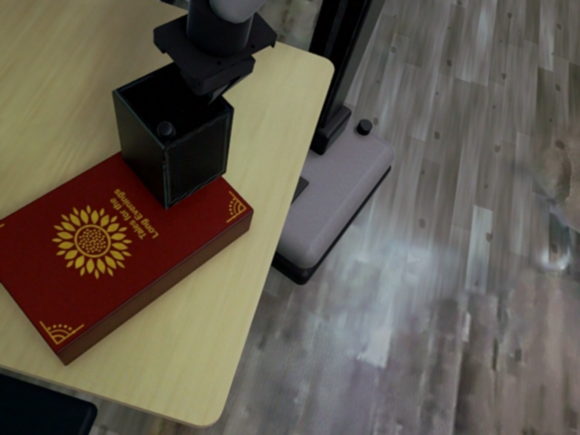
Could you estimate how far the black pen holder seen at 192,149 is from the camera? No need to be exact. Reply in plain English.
Roughly 57 cm from the viewpoint.
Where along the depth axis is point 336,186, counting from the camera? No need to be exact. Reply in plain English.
142 cm.
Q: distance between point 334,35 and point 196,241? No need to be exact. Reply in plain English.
~68 cm
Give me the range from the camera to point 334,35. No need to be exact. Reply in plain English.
The camera is 114 cm from point 334,35.
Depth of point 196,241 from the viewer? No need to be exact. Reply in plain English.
Close to 65 cm.
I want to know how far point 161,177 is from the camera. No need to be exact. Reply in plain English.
Somewhere near 58 cm.
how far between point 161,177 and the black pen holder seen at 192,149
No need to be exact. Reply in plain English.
Looks like 5 cm.
